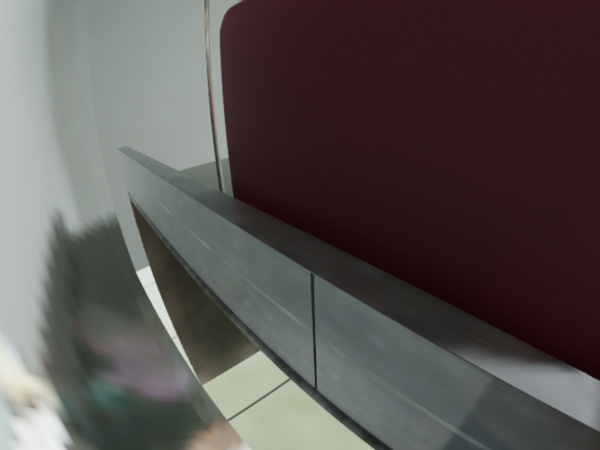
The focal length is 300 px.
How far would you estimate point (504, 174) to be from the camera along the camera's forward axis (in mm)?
100

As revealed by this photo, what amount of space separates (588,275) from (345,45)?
15.6 cm

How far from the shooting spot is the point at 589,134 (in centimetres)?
6.8

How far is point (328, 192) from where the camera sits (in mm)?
187

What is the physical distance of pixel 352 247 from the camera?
185mm

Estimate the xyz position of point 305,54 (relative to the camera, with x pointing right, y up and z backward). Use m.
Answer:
(0.001, 0.102, -0.163)

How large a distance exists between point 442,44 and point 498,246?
0.09 metres

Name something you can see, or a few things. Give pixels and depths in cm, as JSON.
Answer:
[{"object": "wire dish rack", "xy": [211, 97], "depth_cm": 31.6}]

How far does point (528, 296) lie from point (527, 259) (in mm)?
18

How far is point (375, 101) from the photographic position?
13.8cm

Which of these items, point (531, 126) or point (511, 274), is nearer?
point (531, 126)

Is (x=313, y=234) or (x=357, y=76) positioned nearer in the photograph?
(x=357, y=76)

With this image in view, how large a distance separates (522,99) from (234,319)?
31.6cm

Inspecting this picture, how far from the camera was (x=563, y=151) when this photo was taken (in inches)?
3.07

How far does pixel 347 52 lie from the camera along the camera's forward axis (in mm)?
140

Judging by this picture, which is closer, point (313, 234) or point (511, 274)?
point (511, 274)

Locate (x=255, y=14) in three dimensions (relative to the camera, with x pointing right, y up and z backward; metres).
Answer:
(-0.036, 0.154, -0.184)

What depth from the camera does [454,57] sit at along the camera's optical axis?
0.328ft
